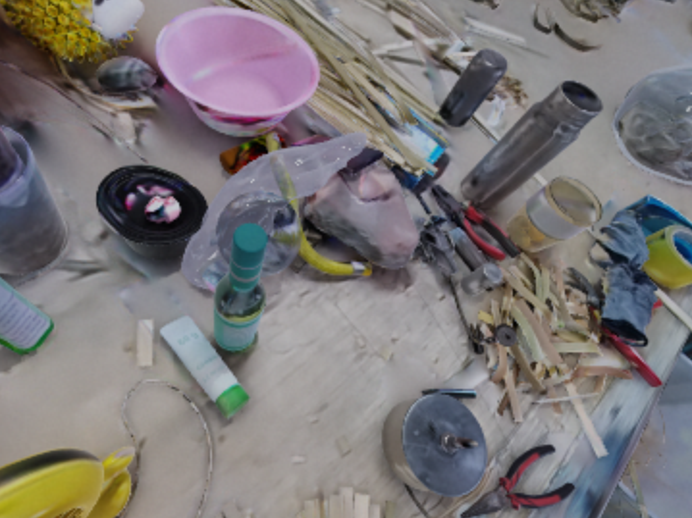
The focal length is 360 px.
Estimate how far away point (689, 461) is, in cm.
103.2
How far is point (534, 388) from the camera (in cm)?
48.8
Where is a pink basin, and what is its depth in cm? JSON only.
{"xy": [274, 66], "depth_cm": 63.3}
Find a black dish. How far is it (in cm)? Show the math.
Pixel: (120, 185)
Edge pixels: (102, 179), (192, 234)
Span in the image = sqrt((192 - 102)^2 + (234 - 179)^2) = 105 px
True span: about 12.2 cm
Depth = focal length * true span / span in the image = 360 * 12.2 / 105 = 41.8 cm
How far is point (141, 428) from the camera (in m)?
0.387
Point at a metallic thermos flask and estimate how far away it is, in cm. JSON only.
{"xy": [567, 104], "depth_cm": 46.3}
